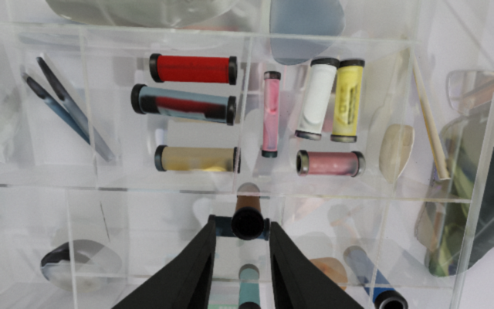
Q1. Relative to the hand, does the red cylinder at (167, 71) fall on the left or right?
A) left
B) right
A1. A)

Q2. how far ahead along the gripper direction is the pink thread spool at (333, 159)
A) 31 mm
B) 49 mm
A2. B)

Q3. From where the fingers are now, what move reaches the slender cream rod at (422, 97)? Give all three directions.
A) 114 mm right, then 58 mm up, then 54 mm forward
B) 114 mm right, then 58 mm down, then 54 mm forward
C) 114 mm left, then 58 mm down, then 54 mm forward
D) 114 mm left, then 58 mm up, then 54 mm forward
A3. A)

